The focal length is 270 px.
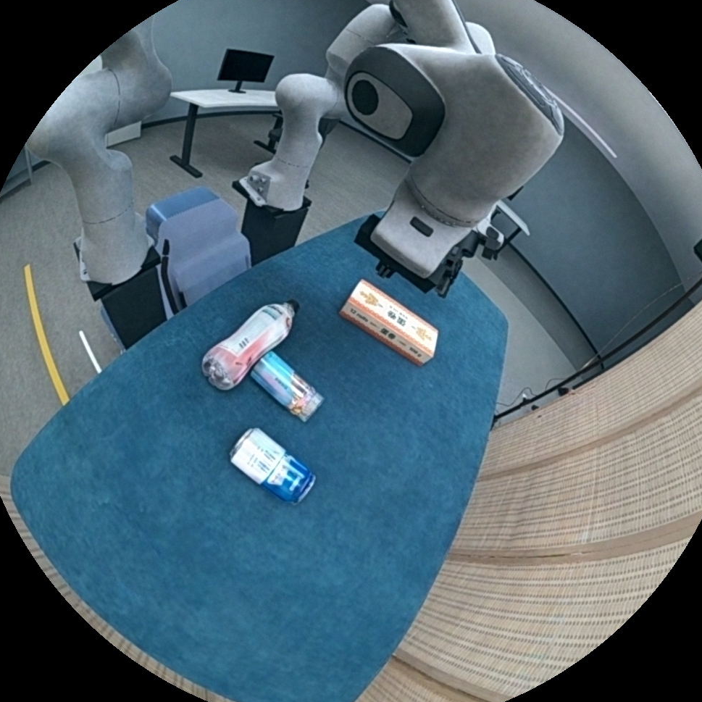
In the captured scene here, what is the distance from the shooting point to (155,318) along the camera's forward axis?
1.772 feet

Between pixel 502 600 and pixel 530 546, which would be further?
pixel 530 546

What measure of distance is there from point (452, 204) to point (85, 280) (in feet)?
2.052

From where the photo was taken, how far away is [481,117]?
0.105 metres

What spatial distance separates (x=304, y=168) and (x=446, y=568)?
1.458 metres

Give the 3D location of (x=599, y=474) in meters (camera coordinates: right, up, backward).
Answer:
(0.876, -0.447, -0.579)

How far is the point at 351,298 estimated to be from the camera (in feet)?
1.801

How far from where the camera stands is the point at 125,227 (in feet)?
1.037

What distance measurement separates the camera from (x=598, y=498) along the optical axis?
505 millimetres

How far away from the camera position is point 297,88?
353 millimetres

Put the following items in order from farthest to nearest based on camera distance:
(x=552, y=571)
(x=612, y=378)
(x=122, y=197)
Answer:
1. (x=612, y=378)
2. (x=552, y=571)
3. (x=122, y=197)

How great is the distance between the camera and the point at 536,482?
0.843 metres

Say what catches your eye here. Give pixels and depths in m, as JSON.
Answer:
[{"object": "orange snack box", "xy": [391, 314], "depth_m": 0.577}, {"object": "plastic bottle", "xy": [260, 326], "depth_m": 0.411}, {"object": "clear plastic jar", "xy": [277, 374], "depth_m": 0.399}]

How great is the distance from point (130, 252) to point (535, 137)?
595mm

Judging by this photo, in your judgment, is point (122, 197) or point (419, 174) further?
point (122, 197)

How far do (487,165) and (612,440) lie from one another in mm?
1135

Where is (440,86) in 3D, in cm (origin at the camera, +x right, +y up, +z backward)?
(5.9, 17.6, -10.7)

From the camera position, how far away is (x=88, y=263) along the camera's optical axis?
305 mm
